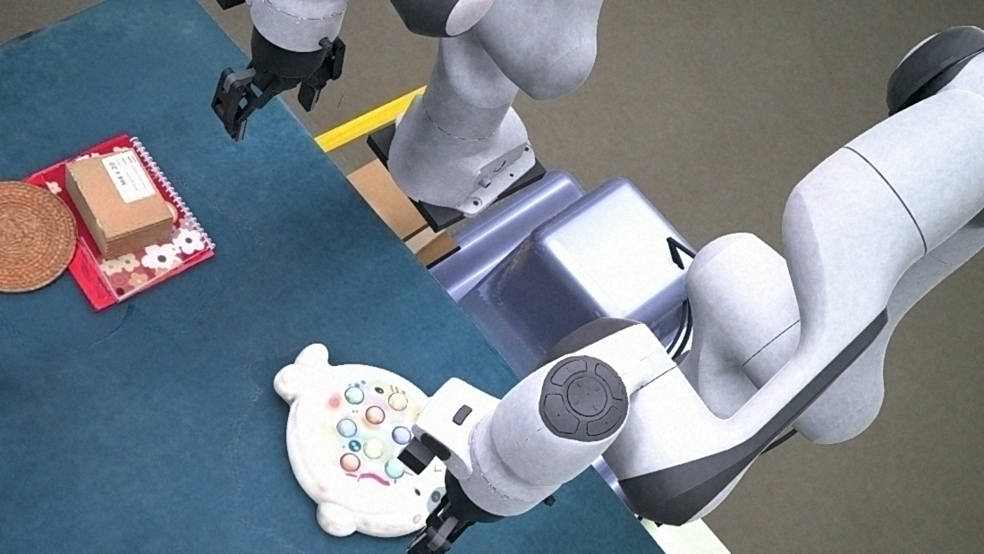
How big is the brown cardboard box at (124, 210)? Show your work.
Actual span ≈ 12.9 cm
Opposite edges: (95, 156), (144, 247)
Apparent span = √((144 − 95)² + (247 − 156)²) = 103 px
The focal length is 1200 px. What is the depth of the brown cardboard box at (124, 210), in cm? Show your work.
Distance from the camera = focal length × actual span / apparent span = 1200 × 12.9 / 103 = 150.3 cm
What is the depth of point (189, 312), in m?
1.52
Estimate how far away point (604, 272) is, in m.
1.67
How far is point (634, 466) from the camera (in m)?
0.98
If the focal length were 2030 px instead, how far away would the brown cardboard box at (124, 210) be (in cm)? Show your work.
Distance from the camera = focal length × actual span / apparent span = 2030 × 12.9 / 103 = 254.2 cm
